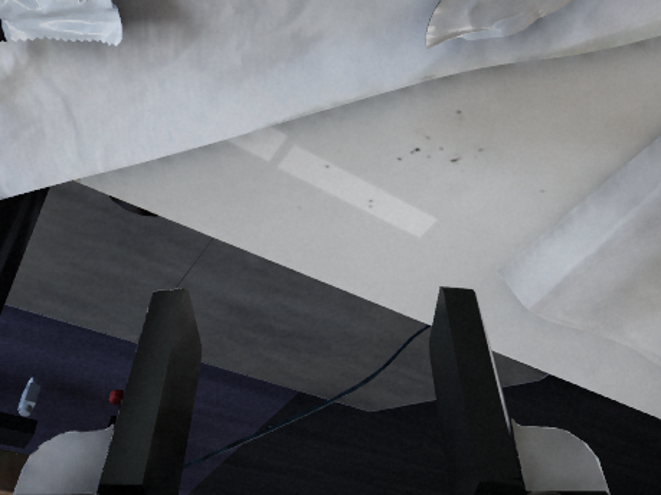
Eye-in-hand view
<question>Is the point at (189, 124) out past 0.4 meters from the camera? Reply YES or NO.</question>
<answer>NO</answer>
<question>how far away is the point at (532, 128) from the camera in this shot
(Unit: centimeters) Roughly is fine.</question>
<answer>roughly 17 centimeters</answer>
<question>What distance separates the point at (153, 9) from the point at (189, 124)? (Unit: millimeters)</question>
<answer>roughly 28 millimeters</answer>
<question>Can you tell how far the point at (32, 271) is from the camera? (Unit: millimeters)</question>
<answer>roughly 1349 millimeters</answer>
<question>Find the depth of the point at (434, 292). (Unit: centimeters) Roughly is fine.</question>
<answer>roughly 22 centimeters</answer>
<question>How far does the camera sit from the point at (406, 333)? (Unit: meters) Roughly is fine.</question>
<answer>roughly 1.67 meters</answer>
